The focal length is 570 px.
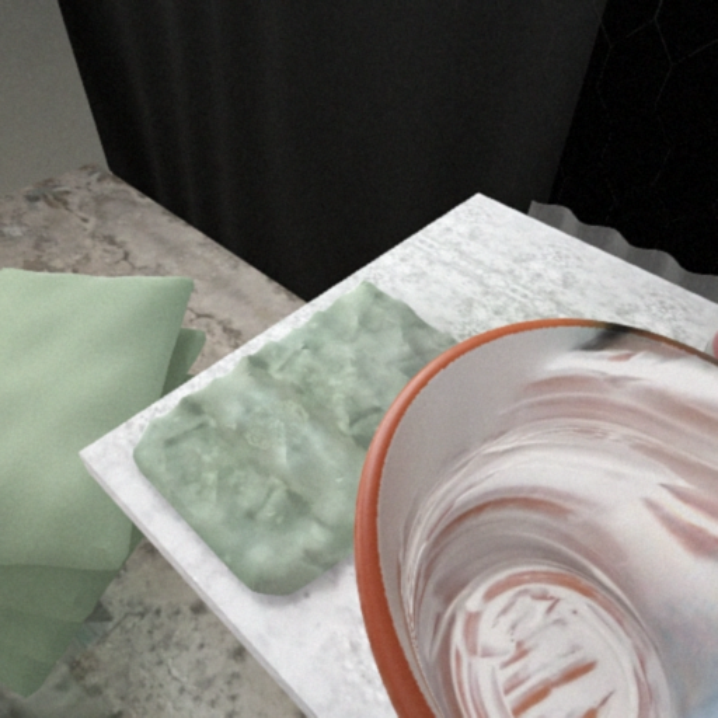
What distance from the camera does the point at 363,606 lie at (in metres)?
0.237

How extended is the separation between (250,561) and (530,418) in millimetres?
230

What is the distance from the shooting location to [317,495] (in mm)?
466

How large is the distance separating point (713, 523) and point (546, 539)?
12.1 cm

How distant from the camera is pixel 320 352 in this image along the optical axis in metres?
0.580

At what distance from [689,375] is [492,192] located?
0.975 meters

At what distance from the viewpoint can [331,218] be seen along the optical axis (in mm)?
1657

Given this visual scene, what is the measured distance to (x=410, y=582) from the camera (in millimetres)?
345

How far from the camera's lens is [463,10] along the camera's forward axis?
1075mm

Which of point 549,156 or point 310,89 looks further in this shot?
point 310,89

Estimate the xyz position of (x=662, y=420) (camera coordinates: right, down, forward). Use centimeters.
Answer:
(20.1, 4.0, 37.6)

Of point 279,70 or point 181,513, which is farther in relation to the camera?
point 279,70

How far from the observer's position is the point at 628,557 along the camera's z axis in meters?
0.425

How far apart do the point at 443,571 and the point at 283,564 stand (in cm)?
12.0

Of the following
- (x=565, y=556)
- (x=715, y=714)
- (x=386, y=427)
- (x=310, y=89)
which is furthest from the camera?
(x=310, y=89)

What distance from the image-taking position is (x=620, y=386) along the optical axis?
0.377 metres

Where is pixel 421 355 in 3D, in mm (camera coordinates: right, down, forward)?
(64, -4, 585)

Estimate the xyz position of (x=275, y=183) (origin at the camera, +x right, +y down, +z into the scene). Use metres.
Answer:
(-0.258, -0.545, 1.763)

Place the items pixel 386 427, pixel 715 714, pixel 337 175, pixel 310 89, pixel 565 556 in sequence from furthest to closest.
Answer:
pixel 337 175 → pixel 310 89 → pixel 565 556 → pixel 715 714 → pixel 386 427

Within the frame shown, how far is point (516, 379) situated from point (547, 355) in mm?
25

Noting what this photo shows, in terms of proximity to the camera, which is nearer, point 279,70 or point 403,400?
point 403,400

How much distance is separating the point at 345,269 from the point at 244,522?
1.355m

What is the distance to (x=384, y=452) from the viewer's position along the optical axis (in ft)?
0.934
